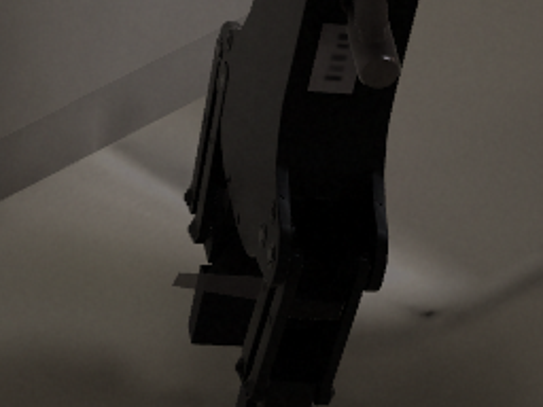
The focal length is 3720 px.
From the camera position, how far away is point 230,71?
0.872m

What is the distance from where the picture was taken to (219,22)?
1013 millimetres

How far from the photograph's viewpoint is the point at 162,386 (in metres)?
0.925

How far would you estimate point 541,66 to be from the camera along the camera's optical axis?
1.031 meters

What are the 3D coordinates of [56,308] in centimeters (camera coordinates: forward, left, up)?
(95.1, 5.5, -2.7)

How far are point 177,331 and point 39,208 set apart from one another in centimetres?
6.4

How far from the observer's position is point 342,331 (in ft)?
2.737

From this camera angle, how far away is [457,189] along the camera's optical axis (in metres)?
0.987

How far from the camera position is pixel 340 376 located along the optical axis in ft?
3.042

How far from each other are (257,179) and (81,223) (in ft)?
0.489

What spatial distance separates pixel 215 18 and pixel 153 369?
0.123 metres

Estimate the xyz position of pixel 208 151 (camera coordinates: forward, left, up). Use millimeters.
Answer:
(887, 15, 12)

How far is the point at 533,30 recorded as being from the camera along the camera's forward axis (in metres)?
1.045

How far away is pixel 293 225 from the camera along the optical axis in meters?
0.827

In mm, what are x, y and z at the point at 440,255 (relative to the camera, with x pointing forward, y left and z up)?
(965, -44, -13)

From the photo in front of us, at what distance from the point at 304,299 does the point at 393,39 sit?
0.232 feet

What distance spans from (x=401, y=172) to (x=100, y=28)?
0.089 metres
